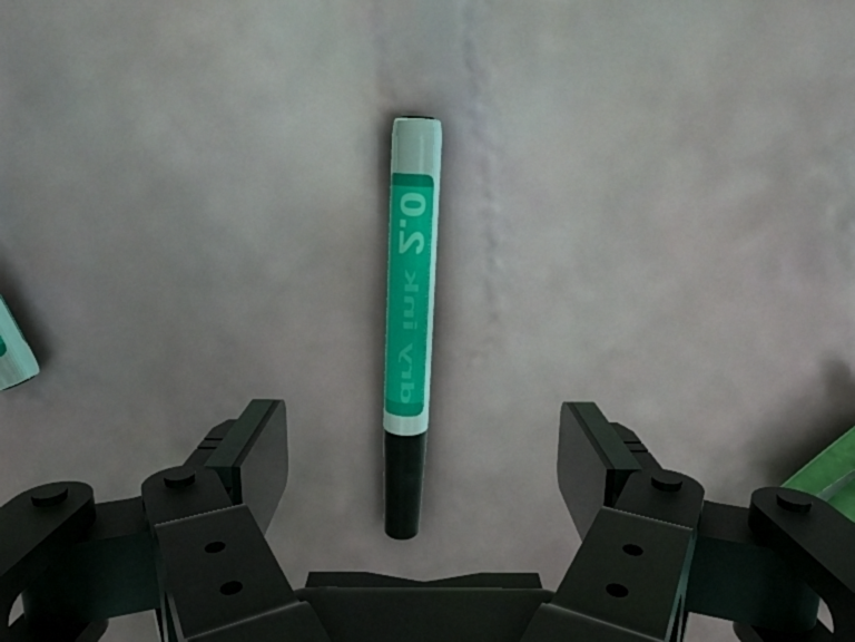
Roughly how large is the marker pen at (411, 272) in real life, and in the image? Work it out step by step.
Real size ≈ 10.9 cm
Edges: (405, 435), (417, 116)
Size in pixels = sqrt((417 - 405)^2 + (435 - 116)^2) = 319 px
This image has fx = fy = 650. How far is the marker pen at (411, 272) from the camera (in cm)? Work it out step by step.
Depth = focal length * real size / size in pixels = 650 * 10.9 / 319 = 22.2 cm
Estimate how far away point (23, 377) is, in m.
0.231
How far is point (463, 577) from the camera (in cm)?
8.7
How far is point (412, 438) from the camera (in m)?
0.235
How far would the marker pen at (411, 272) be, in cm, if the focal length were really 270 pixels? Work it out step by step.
Depth = focal length * real size / size in pixels = 270 * 10.9 / 319 = 9.2 cm
